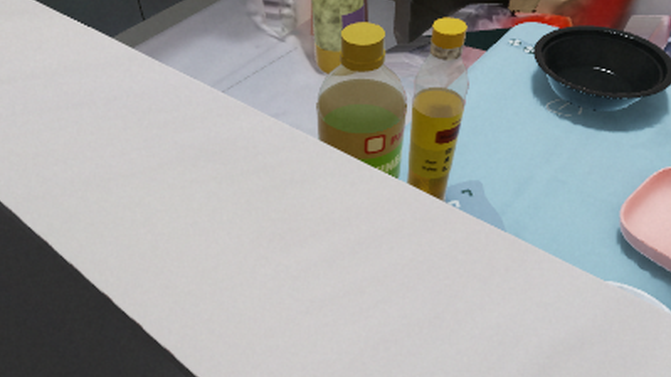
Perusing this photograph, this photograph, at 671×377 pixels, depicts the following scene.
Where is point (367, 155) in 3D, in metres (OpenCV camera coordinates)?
(0.024, -0.024, 0.404)

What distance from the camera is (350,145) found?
0.399m

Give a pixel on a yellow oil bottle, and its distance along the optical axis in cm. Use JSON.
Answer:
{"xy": [444, 76], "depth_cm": 47.1}

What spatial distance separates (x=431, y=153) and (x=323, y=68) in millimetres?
1078

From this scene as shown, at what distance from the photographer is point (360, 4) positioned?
1452mm

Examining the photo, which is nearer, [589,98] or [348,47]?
[348,47]

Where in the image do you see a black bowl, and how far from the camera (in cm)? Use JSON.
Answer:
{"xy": [586, 69], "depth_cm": 75.6}

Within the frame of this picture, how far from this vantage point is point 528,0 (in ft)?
5.072

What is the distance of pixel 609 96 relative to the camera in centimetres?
64.3

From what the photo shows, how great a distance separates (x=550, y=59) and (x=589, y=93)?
0.360 feet

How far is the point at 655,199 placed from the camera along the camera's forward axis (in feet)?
1.926

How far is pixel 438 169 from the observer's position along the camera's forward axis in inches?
21.31

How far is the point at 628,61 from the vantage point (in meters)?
0.735

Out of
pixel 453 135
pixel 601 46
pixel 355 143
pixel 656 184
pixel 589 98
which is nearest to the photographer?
pixel 355 143

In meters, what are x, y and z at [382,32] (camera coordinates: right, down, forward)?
(0.032, -0.104, 0.370)

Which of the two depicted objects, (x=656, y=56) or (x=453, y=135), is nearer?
(x=453, y=135)

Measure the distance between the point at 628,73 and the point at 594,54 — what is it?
0.049 m

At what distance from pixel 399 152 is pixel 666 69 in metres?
0.447

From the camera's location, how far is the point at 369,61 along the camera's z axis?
0.370 meters
